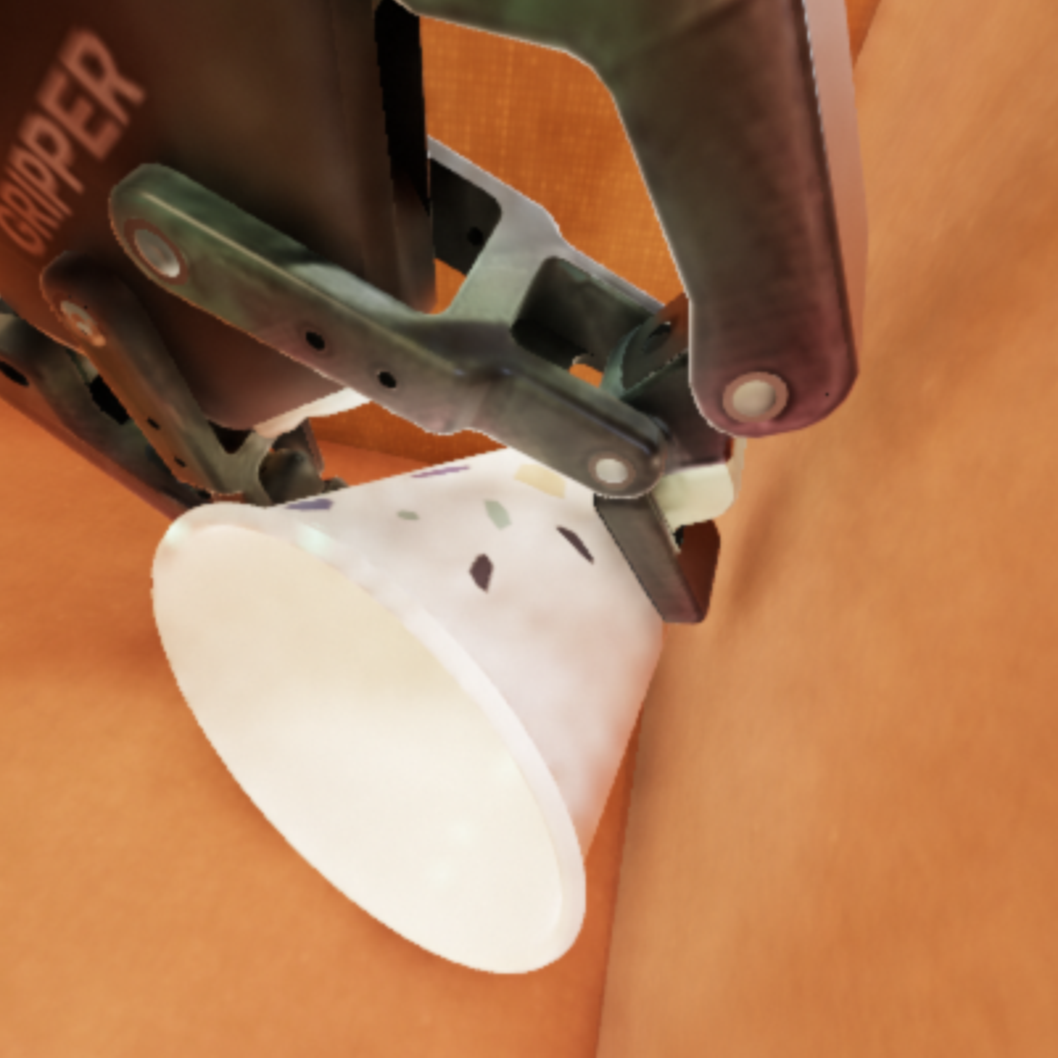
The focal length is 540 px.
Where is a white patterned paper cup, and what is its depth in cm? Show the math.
Pixel: (484, 613)
Endpoints: (329, 493), (580, 925)
Apparent size = √((580 - 329)² + (925 - 493)²) = 500 px
Physical size ≈ 6.3 cm
Depth = focal length × physical size / apparent size = 540 × 6.3 / 500 = 6.8 cm
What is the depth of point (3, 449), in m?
0.202
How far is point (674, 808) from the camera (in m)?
0.103
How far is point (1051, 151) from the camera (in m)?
0.046
